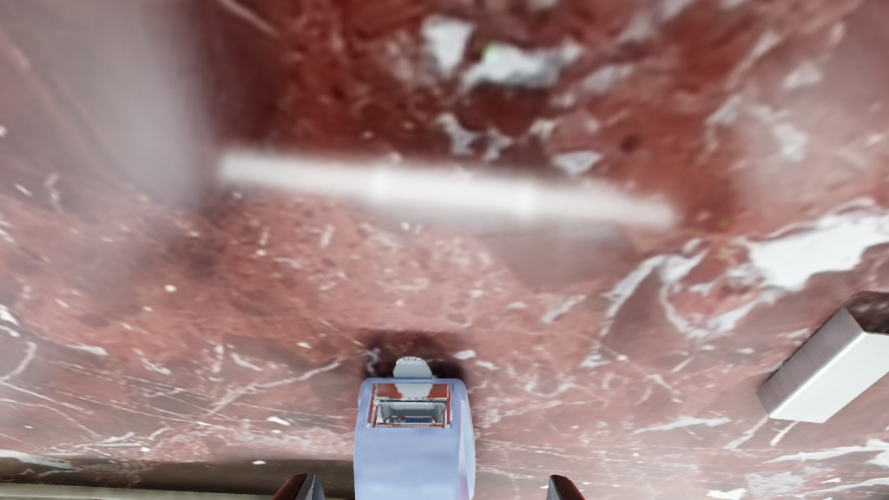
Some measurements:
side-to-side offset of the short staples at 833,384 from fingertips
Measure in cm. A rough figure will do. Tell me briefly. It comes to 8 cm to the right.
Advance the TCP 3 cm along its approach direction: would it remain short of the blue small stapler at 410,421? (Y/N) N
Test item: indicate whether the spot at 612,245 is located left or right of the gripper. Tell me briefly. Pretty sure it's right.
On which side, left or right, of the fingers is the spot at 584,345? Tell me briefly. I'm going with right.
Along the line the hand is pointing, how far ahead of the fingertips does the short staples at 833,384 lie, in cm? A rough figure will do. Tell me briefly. Around 1 cm forward.
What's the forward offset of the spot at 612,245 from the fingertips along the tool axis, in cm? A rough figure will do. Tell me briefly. 1 cm.
